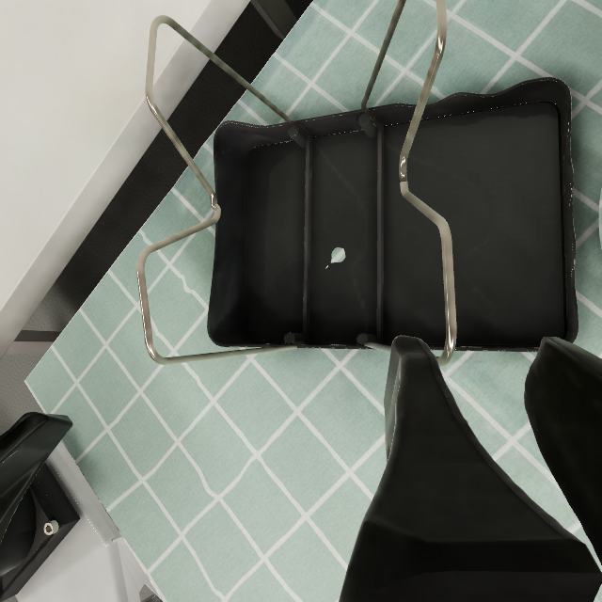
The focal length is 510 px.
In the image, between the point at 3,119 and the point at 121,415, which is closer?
the point at 121,415

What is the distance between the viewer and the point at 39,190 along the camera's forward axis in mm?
431

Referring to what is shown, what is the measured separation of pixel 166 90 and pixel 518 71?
0.857 feet

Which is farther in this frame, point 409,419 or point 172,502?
point 172,502

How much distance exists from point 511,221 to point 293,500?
0.208 m

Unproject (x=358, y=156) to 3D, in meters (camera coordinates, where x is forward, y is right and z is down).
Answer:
(0.314, 0.036, -0.089)

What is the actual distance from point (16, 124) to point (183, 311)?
0.830 feet

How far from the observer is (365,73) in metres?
0.320

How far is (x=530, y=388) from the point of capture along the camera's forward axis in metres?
0.118

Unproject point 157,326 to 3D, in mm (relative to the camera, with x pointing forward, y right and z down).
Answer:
(366, -103, 19)

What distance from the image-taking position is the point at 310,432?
313 mm

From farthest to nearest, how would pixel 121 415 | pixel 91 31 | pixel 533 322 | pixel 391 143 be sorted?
1. pixel 91 31
2. pixel 121 415
3. pixel 391 143
4. pixel 533 322

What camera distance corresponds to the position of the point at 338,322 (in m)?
0.309

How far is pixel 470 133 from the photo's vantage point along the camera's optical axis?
0.288 meters

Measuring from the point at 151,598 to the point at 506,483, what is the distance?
46.3cm

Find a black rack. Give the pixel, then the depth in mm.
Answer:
(424, 208), 163 mm

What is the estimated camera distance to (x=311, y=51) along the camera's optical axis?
1.104 feet

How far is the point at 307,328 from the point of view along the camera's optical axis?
1.027 ft
